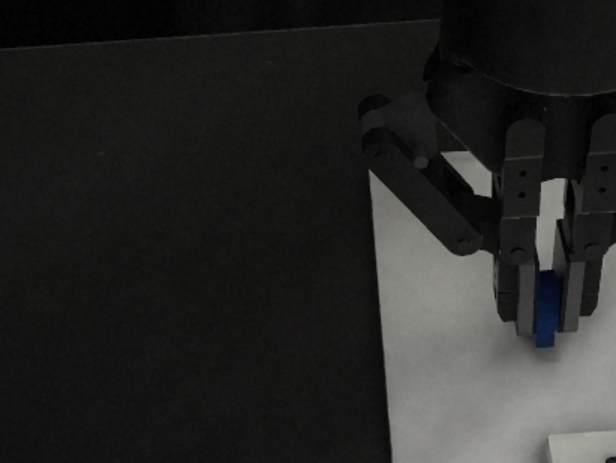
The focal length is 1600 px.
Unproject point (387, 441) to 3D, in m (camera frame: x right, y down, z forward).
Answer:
(0.027, 0.073, 0.552)

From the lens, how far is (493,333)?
57.9cm

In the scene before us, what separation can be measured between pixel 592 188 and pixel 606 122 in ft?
0.095

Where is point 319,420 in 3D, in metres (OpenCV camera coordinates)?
(0.004, 0.066, 0.561)

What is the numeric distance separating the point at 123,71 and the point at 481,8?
11.85 inches

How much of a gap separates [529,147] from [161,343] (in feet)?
0.570

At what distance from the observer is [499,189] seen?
0.516 m

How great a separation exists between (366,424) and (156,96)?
211mm

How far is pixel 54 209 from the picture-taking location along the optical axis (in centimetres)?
65.3

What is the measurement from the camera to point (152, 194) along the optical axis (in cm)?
65.6

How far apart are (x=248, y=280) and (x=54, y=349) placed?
77 millimetres

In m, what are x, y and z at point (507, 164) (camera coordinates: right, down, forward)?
(0.062, -0.021, 0.498)

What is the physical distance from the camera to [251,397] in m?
0.571

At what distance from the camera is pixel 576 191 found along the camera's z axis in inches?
20.47

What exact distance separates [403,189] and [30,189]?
0.210m

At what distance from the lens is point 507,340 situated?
1.890 ft

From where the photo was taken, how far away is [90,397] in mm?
575

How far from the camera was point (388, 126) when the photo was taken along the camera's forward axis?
50.2 centimetres
